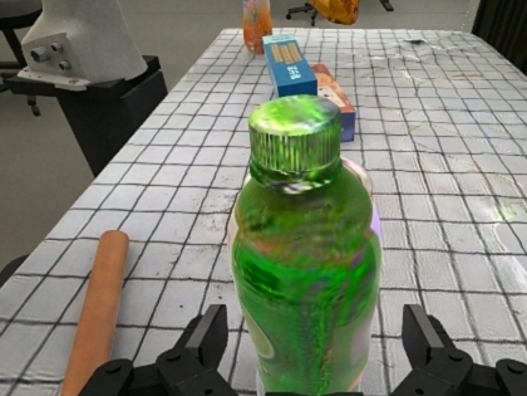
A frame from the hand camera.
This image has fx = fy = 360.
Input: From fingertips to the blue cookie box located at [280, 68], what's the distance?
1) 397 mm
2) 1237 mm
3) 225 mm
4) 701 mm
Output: 1
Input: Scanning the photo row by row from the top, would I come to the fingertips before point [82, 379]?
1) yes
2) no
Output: 1
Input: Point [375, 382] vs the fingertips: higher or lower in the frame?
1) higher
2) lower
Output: 2
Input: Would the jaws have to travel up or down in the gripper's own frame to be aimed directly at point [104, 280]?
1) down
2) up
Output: 1
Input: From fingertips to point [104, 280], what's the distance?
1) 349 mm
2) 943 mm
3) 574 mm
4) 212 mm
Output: 4
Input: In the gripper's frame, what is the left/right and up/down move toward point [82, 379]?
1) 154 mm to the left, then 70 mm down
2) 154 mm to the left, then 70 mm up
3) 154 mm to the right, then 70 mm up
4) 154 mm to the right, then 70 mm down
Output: 1
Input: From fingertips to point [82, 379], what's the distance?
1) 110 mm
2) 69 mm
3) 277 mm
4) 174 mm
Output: 4
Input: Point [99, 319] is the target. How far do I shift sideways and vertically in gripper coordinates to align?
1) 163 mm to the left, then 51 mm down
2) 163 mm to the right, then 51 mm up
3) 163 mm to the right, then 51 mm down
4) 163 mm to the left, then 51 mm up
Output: 1
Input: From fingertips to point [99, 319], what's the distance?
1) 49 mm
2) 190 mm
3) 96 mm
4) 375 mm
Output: 2
